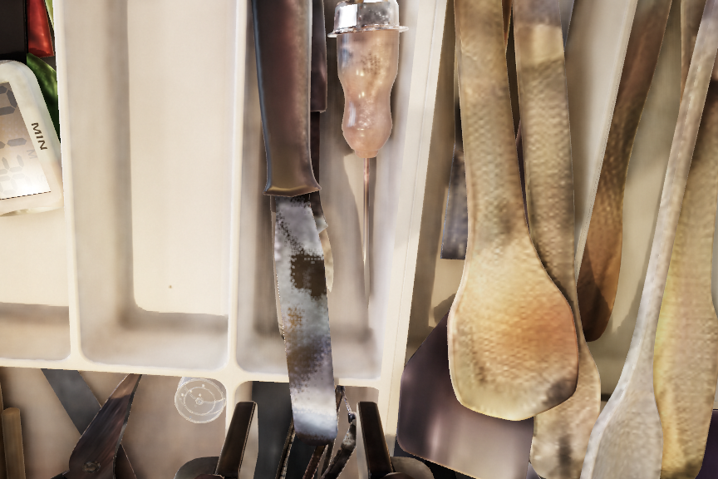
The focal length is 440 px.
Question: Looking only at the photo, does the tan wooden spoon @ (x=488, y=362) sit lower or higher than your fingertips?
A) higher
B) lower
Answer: A)

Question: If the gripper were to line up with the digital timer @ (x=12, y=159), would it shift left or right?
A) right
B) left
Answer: B)

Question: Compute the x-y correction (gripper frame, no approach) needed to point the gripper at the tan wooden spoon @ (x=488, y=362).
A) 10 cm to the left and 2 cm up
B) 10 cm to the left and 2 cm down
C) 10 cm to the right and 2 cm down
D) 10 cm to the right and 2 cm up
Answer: C)

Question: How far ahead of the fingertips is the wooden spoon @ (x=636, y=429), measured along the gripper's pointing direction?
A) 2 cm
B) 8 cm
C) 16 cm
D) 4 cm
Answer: B)

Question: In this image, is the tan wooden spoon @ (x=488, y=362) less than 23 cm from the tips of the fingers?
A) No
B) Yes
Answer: B)

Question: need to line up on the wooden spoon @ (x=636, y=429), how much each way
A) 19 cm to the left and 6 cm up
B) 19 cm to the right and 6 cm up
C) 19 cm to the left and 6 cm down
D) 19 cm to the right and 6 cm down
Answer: D)

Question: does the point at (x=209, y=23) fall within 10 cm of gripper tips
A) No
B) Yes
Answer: A)

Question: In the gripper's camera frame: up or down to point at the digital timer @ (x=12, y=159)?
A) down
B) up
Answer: B)

